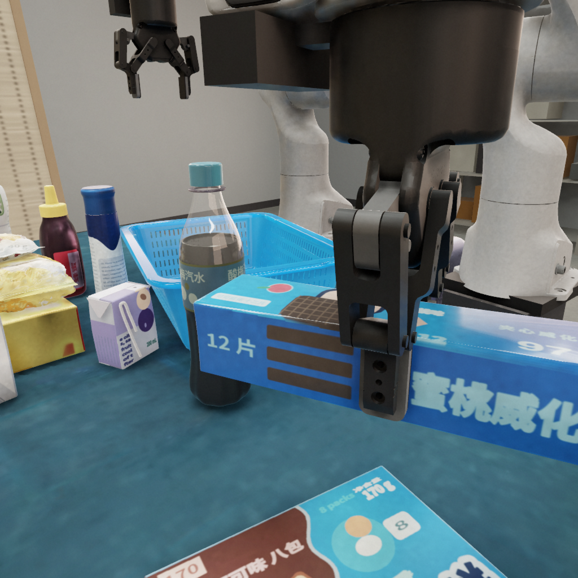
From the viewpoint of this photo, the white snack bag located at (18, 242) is 59.1 cm away.
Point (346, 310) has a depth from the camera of 18.4 cm.
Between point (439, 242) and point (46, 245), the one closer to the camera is point (439, 242).
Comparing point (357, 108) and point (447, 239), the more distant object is point (447, 239).
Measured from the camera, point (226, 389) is 46.9 cm away.
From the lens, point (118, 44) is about 78.1 cm away.
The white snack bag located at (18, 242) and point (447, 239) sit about 54.5 cm from each other.
